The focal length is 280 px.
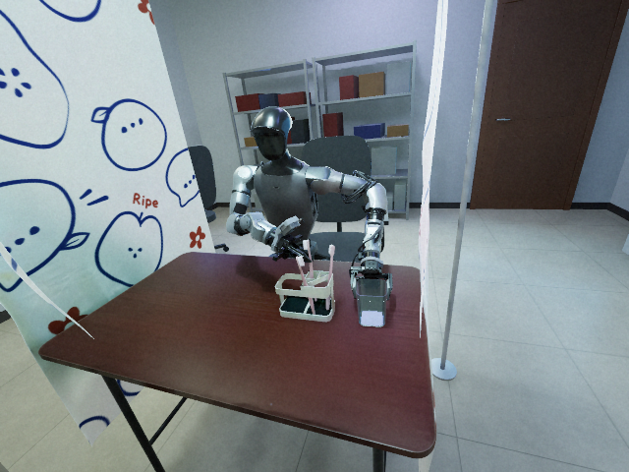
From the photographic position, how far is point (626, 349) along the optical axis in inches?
56.06

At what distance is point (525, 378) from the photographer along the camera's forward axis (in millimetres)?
1333

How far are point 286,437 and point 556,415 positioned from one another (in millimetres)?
1149

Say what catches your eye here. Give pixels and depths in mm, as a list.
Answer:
- white toothbrush holder (299, 305): 804 mm
- translucent cup (376, 300): 670 mm

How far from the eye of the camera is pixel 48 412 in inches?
55.25

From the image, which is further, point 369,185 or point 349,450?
point 349,450

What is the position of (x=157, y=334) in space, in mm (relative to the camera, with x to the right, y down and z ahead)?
(-433, 273, 762)

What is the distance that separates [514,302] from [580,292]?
466 millimetres

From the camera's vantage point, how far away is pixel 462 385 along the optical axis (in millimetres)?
1326

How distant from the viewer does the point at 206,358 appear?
66.8 cm

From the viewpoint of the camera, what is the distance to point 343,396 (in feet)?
1.79

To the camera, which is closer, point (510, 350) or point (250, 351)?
point (250, 351)

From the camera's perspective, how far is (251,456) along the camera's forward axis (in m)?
1.13

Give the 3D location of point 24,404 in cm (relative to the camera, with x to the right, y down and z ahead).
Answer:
(-153.5, 89.1, 145.9)

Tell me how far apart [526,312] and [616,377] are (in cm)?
48.3

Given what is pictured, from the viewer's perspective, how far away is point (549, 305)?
1.77 metres

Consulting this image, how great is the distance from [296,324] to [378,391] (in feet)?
0.90
